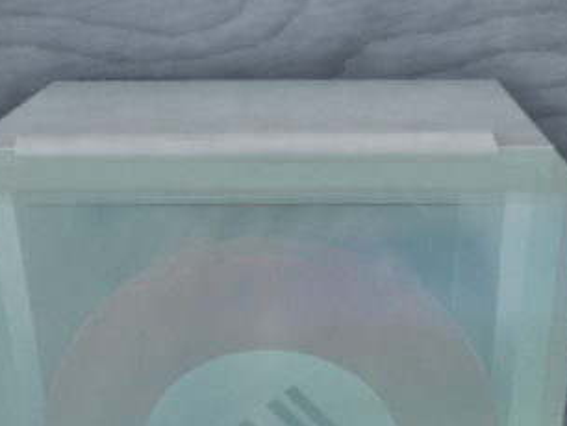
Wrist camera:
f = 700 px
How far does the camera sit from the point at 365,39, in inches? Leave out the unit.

4.5

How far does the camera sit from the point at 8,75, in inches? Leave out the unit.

4.8

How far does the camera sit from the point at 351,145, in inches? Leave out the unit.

3.4

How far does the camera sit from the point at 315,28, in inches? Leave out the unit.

4.5

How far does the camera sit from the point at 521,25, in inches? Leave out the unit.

4.4

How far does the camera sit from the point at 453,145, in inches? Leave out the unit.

3.4

